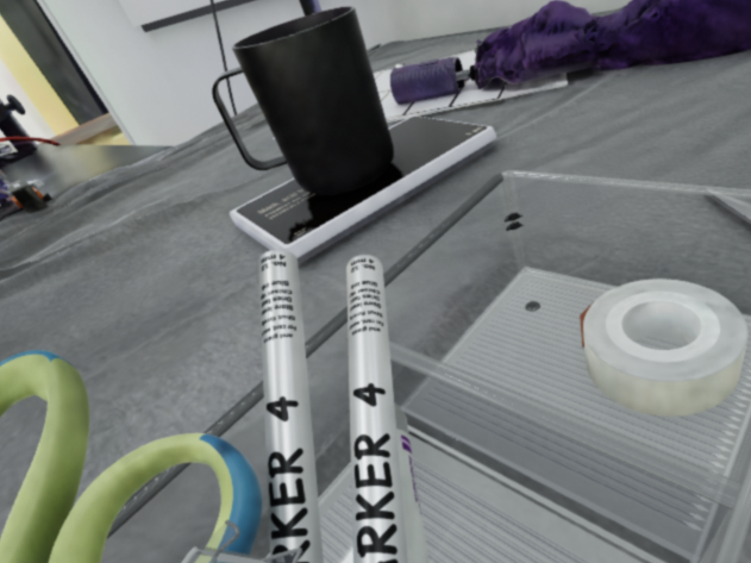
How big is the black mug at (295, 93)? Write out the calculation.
Actual span: about 12.4 cm
Edge pixels: (276, 25), (323, 194)
Apparent span = sqrt((323 - 276)^2 + (194 - 25)^2) = 175 px
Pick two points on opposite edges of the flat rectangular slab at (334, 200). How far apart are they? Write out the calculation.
Actual span: about 19.4 cm
Edge pixels: (257, 241), (478, 125)
Apparent span = sqrt((478 - 257)^2 + (241 - 125)^2) = 250 px
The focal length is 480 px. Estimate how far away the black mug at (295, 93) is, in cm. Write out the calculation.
Depth = focal length * actual span / apparent span = 480 * 12.4 / 175 = 34.0 cm
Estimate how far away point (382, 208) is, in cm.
34.4
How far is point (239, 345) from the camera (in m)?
0.270
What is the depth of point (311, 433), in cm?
13.7
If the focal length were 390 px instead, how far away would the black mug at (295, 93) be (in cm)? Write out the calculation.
Depth = focal length * actual span / apparent span = 390 * 12.4 / 175 = 27.6 cm
